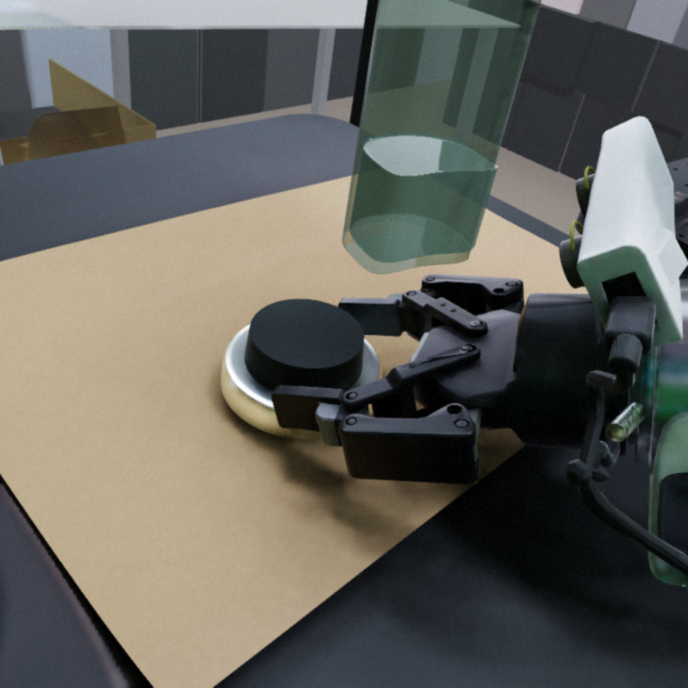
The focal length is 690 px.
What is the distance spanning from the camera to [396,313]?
0.392m

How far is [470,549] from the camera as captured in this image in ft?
1.047

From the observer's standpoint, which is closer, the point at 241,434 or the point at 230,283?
the point at 241,434

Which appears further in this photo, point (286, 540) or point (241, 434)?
point (241, 434)

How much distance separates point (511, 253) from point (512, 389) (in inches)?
11.01

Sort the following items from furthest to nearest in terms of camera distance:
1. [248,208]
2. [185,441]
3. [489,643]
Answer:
[248,208]
[185,441]
[489,643]

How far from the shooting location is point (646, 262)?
206 millimetres

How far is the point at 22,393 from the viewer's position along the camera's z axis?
0.355m

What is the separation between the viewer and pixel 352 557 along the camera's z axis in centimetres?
29.1

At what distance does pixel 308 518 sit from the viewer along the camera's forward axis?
31.1 cm

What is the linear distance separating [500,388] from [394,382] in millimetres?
47

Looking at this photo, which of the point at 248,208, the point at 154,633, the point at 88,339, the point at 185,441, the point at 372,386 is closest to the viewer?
the point at 154,633

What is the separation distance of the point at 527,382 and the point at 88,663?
0.674 feet

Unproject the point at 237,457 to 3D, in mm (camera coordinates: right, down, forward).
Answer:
(-53, 56, 341)

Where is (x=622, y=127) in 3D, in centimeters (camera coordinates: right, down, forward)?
(12.3, -9.6, 30.3)

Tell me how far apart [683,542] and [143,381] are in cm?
27.1

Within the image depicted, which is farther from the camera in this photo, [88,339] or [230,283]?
[230,283]

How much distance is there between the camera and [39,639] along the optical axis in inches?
10.20

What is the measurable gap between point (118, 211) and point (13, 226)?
74 millimetres

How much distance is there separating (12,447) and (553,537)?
10.35 inches

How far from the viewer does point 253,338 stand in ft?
1.169

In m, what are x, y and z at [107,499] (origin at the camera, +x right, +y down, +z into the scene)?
(-0.107, 0.070, 0.310)

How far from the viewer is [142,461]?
0.331 metres
